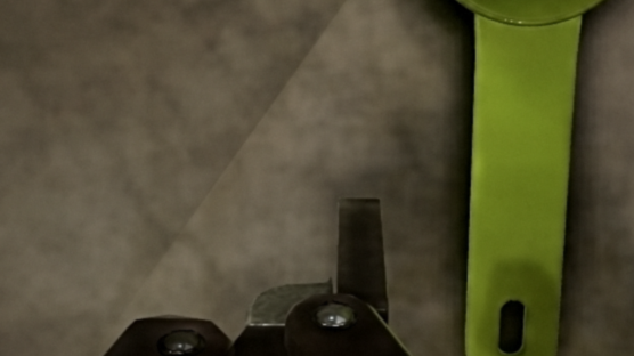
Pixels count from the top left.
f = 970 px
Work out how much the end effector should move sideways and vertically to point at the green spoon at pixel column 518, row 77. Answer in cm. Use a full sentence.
To face the green spoon head-on, the hand should translate 0 cm to the right and 2 cm up.

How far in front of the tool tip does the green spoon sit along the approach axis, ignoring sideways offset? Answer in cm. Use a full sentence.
The gripper's remaining advance to be level with the green spoon is 3 cm.

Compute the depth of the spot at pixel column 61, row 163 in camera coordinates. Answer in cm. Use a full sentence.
The distance from the camera to the spot at pixel column 61, row 163 comes out to 21 cm.

